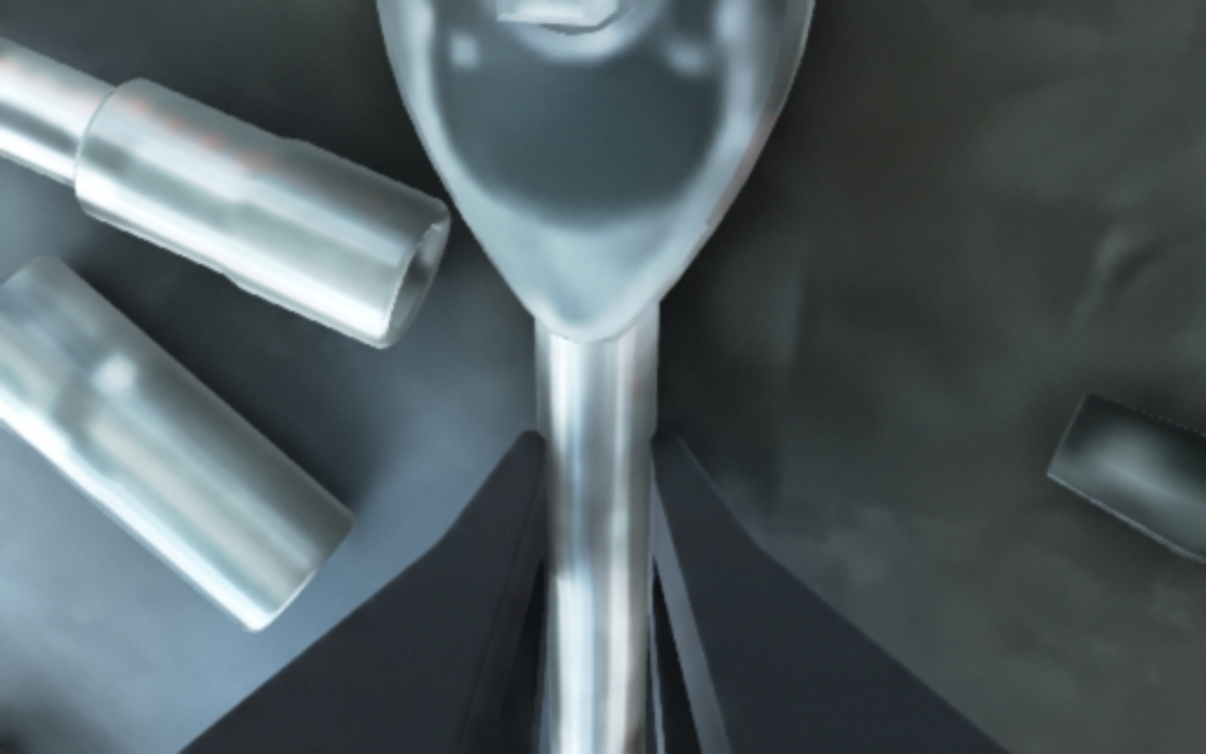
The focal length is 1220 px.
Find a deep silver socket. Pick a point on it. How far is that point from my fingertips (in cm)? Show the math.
Where the fingertips would meet: at (598, 470), depth ≈ 14.6 cm
Deep silver socket: at (111, 441), depth ≈ 14.5 cm
Forward = object depth - fingertip depth = 14.5 - 14.6 = -0.1 cm
Right of the fingertips ≈ -5.8 cm
Down from the fingertips ≈ -0.4 cm
Total distance = sqrt(forward^2 + right^2 + down^2) = sqrt((-0.1)^2 + (-5.8)^2 + (-0.4)^2) = 5.8 cm
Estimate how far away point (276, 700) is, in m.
0.08
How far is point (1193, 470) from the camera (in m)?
0.13
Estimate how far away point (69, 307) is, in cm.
14.7
